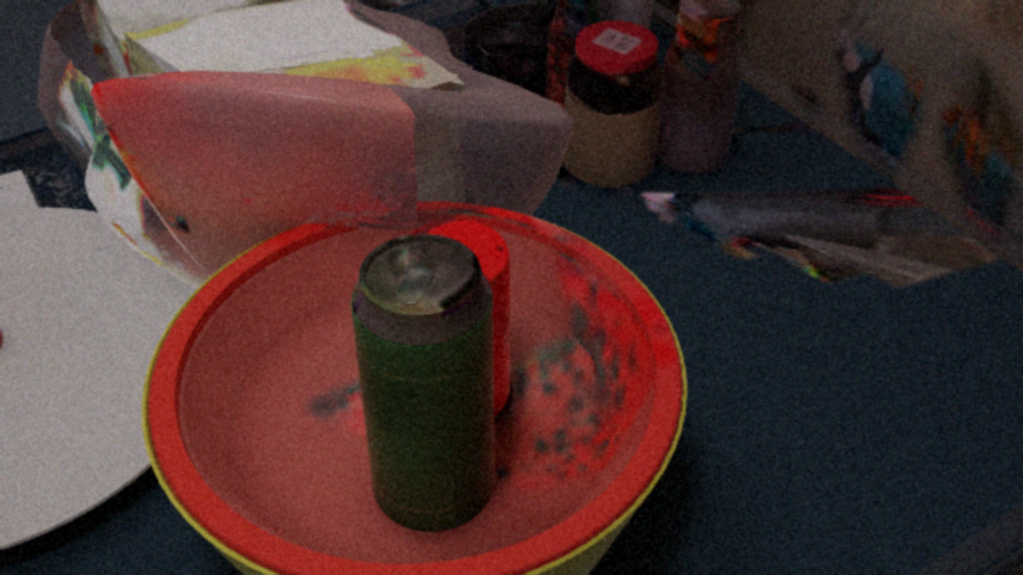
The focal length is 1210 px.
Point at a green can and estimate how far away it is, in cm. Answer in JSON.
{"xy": [433, 452], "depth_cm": 47.9}
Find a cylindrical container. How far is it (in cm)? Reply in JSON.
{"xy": [696, 69], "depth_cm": 73.4}
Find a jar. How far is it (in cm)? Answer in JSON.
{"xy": [617, 115], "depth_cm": 73.6}
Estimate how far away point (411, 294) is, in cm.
44.3
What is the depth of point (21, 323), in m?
0.67
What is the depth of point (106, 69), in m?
0.79
